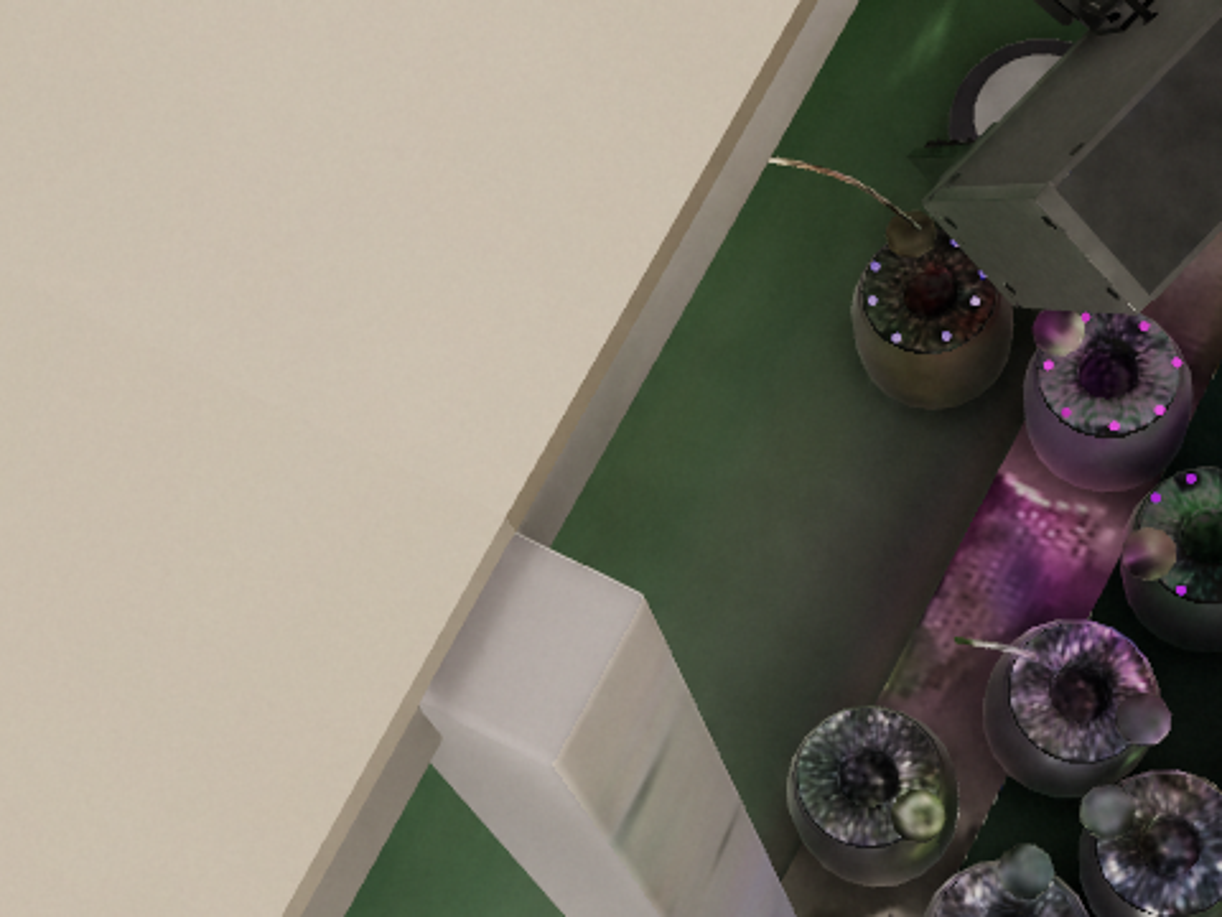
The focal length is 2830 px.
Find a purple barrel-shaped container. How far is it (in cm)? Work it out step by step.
Position in the image: (1095, 419)
Endpoints: (1023, 401), (1190, 401)
Span in pixels = 1190 - 1023 = 167 px
Physical span: about 5.1 cm
Depth = focal length * physical span / span in pixels = 2830 * 5.1 / 167 = 86.4 cm
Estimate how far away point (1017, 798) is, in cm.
88.6
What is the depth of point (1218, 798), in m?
0.827
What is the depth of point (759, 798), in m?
0.910
